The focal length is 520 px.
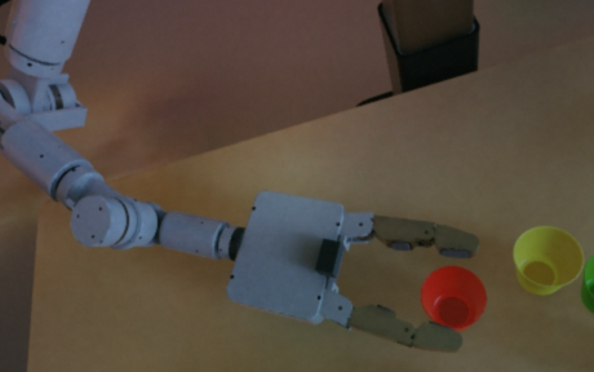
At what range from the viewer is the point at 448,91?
87.6 centimetres

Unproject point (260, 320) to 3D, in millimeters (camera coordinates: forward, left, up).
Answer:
(788, 56, -205)

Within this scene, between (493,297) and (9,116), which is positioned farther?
(9,116)

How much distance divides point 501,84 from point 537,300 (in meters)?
0.355

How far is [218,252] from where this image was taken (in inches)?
27.40

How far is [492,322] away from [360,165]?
0.311 meters

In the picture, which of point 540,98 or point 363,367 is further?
point 540,98

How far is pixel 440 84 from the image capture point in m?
0.886

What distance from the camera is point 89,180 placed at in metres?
0.721

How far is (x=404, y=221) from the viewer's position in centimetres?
64.2

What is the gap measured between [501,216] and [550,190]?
79mm

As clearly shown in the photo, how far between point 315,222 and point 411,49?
0.380 meters

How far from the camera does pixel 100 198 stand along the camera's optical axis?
25.46 inches

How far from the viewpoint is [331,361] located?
734 millimetres

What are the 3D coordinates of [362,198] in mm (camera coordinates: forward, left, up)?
(832, -104, -20)

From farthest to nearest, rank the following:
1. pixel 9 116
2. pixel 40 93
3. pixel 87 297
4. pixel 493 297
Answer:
pixel 87 297, pixel 40 93, pixel 9 116, pixel 493 297

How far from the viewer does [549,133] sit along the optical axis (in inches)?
31.32

